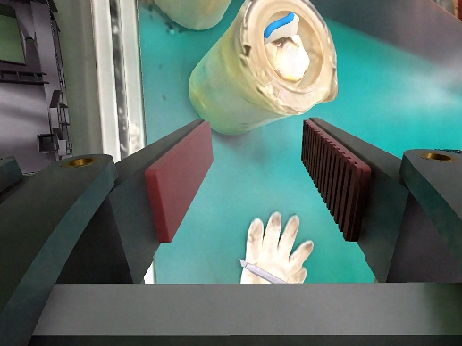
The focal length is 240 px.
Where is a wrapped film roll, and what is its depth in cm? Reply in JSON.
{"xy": [239, 94], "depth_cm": 23.8}
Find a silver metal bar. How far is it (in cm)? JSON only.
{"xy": [263, 273], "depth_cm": 37.6}
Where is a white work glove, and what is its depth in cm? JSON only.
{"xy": [274, 265], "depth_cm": 39.2}
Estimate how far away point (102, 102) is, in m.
0.250
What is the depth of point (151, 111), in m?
0.309
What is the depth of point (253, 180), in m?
0.387
